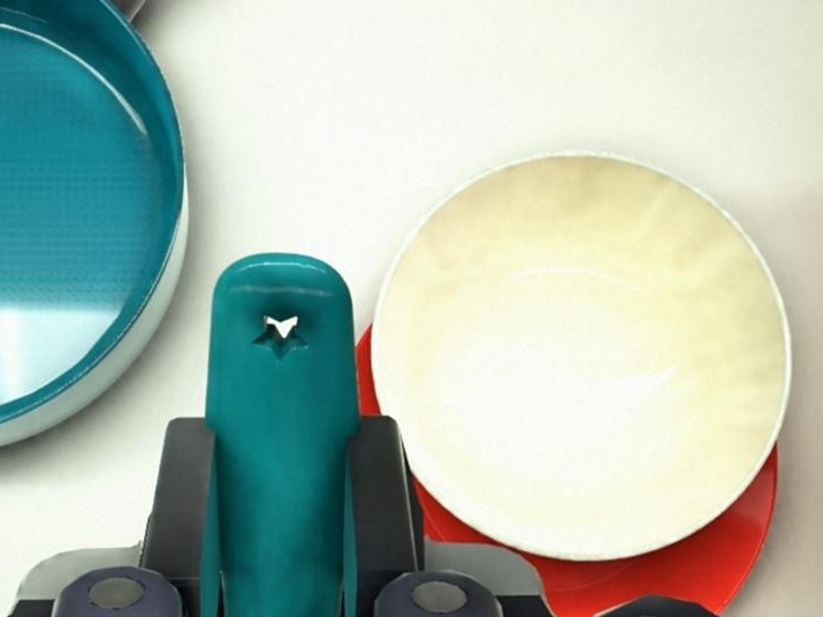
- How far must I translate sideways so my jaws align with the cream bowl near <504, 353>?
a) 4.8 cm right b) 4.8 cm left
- a
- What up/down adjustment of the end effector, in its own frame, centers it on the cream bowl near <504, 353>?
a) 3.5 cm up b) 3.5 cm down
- b
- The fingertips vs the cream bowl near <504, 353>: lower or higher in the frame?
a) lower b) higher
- a
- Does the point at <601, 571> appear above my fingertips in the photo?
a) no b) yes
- a
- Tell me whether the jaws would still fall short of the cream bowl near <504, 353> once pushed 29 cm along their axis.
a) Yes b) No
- b
